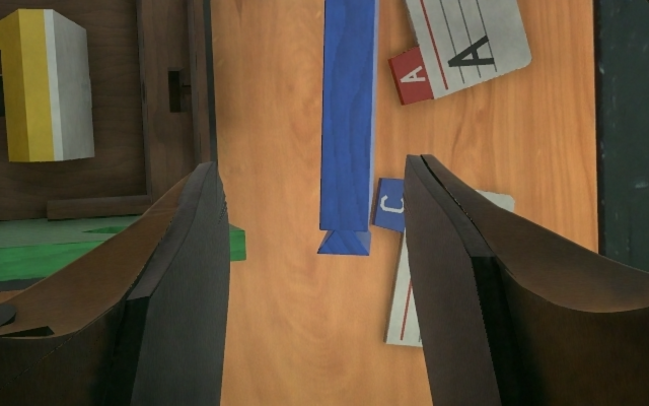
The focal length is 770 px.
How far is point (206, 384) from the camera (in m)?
0.123
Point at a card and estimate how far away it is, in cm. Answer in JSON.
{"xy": [466, 34], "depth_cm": 39.3}
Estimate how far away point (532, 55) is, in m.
0.412
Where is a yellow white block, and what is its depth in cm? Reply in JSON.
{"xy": [50, 86], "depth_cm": 26.6}
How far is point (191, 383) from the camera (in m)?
0.108
